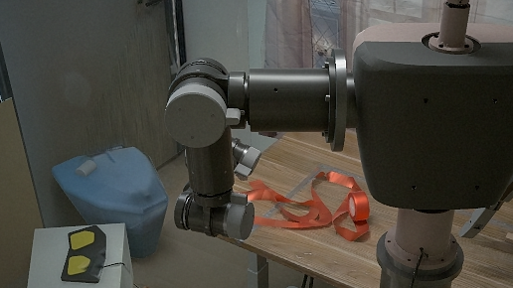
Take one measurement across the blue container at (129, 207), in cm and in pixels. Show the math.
Actual size ~ 51.6 cm
Opposite edges: (92, 154), (157, 246)
Size in pixels = sqrt((157 - 92)**2 + (246 - 154)**2) = 113 px
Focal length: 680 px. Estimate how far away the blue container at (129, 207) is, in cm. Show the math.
Distance from the camera = focal length * actual size / size in pixels = 680 * 51.6 / 113 = 310.5 cm
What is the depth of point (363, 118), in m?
1.04
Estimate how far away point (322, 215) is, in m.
2.00
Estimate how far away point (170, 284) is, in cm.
302.2
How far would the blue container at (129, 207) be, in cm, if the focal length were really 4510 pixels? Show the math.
Distance from the camera = focal length * actual size / size in pixels = 4510 * 51.6 / 113 = 2059.4 cm
